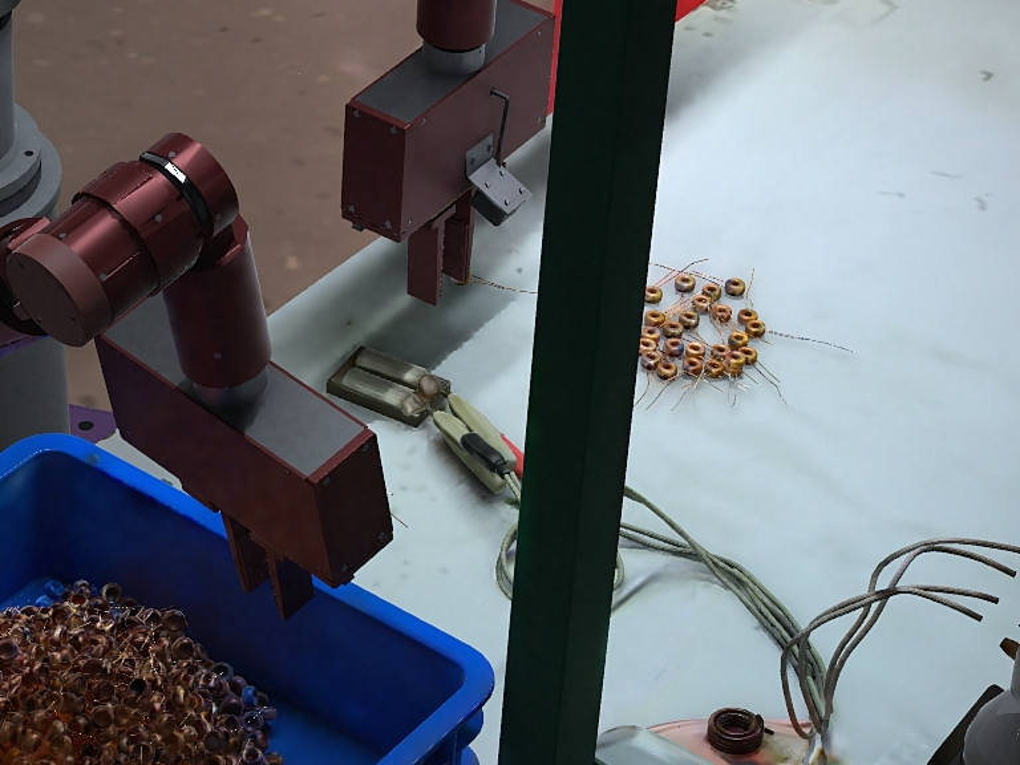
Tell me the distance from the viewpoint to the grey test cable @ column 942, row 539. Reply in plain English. That's 7 feet.
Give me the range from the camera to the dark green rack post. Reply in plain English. I'd say 6 feet.
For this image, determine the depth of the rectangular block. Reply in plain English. Close to 7 feet.
